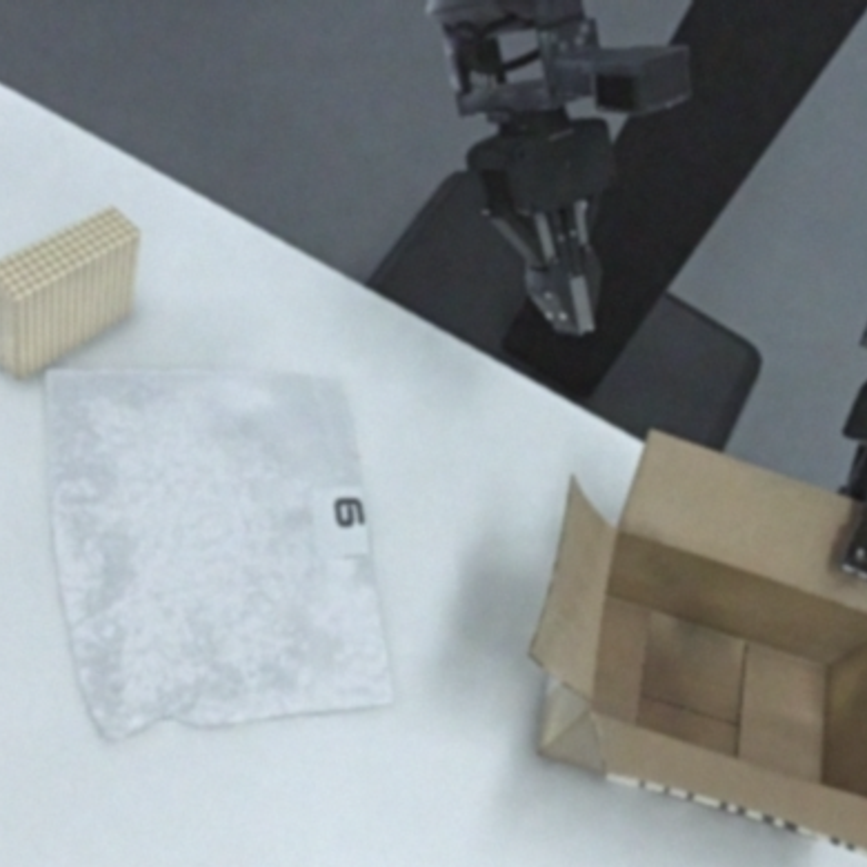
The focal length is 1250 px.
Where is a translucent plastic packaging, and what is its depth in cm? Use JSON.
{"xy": [252, 556], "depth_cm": 86.8}
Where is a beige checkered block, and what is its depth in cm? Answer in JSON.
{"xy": [41, 290], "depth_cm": 81.0}
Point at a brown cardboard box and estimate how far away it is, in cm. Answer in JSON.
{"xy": [768, 676], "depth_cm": 93.9}
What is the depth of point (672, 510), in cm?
85.2
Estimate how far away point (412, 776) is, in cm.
83.0
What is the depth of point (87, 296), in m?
0.862
